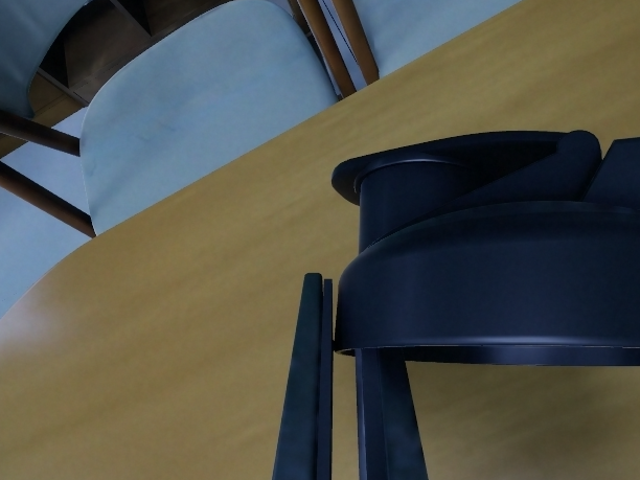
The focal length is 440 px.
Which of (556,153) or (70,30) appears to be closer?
(556,153)

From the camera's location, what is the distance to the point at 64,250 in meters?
1.334

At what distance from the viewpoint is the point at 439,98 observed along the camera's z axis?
355 millimetres

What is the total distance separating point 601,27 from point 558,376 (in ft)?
0.860

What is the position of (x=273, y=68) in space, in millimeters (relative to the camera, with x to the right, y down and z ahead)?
(-68, -254, 659)

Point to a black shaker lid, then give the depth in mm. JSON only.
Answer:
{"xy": [562, 278], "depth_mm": 65}

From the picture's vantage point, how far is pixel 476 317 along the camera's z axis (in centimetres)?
6.8

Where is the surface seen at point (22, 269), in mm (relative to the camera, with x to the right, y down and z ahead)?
(-902, 90, 1371)

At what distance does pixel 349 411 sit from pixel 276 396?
0.187 feet

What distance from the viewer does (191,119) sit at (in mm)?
681

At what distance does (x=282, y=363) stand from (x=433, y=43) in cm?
46.4

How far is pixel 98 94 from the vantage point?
0.794 m

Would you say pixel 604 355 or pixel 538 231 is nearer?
pixel 538 231

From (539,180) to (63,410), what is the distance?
0.428 meters

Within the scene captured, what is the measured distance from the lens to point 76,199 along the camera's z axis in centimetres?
139.1

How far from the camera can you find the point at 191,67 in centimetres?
72.1

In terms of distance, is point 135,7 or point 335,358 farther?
point 135,7

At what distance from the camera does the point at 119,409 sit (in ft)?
1.197
